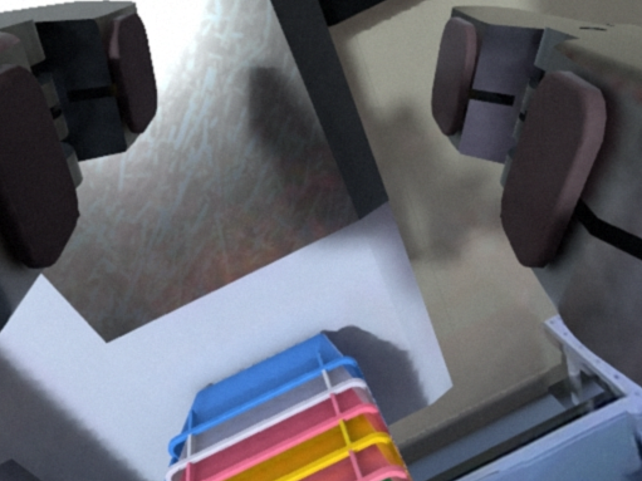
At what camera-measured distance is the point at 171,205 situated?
0.342 metres

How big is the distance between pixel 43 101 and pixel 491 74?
9.7 cm

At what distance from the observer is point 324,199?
0.375 meters

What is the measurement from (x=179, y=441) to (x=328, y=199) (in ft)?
0.827

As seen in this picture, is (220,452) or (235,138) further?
(220,452)

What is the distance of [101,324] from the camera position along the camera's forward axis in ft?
1.232

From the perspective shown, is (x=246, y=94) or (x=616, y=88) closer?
(x=616, y=88)

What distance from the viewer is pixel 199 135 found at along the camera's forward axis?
32.3 cm

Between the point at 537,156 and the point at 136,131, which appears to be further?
the point at 136,131

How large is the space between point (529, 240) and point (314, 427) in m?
0.300

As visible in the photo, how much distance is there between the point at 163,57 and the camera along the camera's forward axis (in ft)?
0.960

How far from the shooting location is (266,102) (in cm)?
32.4

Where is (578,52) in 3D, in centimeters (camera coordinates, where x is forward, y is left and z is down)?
(6.5, -4.0, -2.9)

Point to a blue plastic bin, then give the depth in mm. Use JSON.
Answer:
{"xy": [212, 408], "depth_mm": 396}

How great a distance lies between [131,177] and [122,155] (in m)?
0.019

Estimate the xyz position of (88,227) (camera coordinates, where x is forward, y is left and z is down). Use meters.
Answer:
(0.334, 0.191, -0.011)

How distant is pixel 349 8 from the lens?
2.563 ft

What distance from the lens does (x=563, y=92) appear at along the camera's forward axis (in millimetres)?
61
